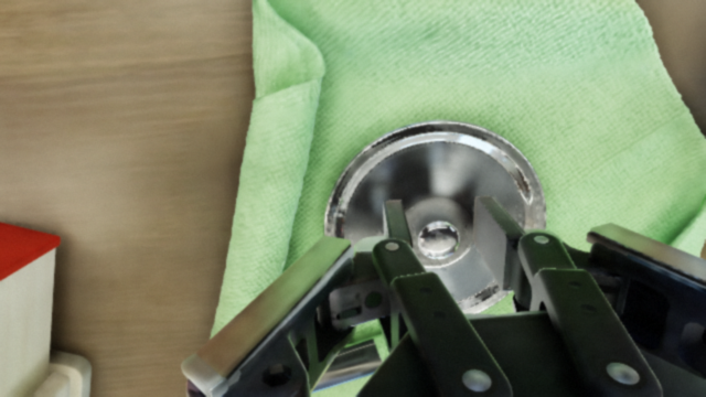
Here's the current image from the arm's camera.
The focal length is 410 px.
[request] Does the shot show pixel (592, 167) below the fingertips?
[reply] No.
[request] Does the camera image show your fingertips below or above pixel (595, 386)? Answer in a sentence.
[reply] In the camera image, the fingertips are above pixel (595, 386).
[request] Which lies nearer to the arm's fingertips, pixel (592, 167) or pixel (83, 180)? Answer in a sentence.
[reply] Pixel (592, 167) — that one's closer.
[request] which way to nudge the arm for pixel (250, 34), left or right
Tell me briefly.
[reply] Left, I think.
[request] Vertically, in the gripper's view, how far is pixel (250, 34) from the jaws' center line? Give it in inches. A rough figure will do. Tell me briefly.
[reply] 3 inches up in the tool frame.
